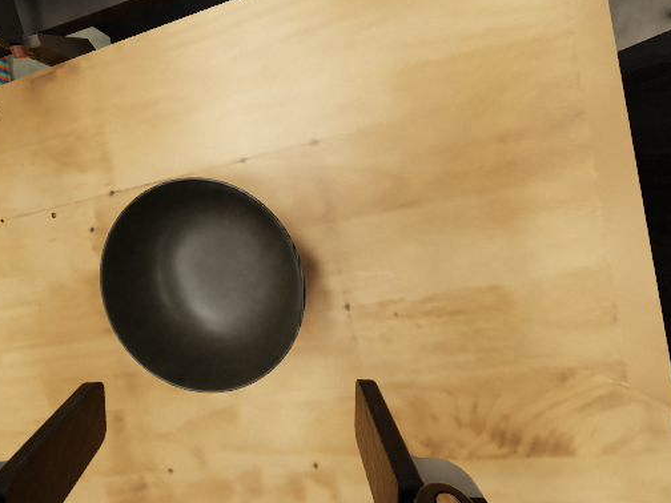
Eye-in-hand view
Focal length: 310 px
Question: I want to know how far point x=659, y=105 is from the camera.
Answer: 14.5 inches.

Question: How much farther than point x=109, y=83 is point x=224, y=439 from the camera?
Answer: 3.4 inches.

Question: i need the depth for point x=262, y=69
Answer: 9.9 inches.

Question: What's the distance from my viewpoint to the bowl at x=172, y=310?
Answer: 11.2 inches.

